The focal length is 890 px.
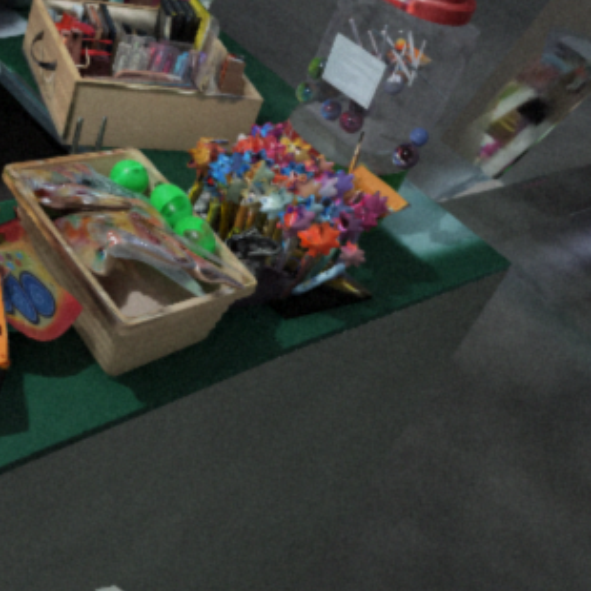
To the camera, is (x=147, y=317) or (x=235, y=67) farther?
(x=235, y=67)

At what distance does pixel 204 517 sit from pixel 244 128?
0.537m

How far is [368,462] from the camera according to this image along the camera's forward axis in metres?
1.524

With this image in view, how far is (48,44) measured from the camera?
1.183 m

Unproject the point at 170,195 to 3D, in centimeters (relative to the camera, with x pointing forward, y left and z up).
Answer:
(93.3, 13.2, 10.6)

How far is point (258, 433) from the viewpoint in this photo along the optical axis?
1102mm

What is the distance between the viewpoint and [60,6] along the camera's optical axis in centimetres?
126.8

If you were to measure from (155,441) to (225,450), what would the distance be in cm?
16.3

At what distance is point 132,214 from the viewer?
896 millimetres

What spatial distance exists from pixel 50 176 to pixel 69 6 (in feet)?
1.615

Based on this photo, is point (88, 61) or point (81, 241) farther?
point (88, 61)

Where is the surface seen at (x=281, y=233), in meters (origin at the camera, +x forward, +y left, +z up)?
(1.067, 0.018, 0.074)

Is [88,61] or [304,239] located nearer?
[304,239]

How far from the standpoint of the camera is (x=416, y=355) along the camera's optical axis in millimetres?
1311

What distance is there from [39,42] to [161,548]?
0.713 metres

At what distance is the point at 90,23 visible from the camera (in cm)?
123.3

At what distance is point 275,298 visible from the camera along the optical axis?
103.4 cm
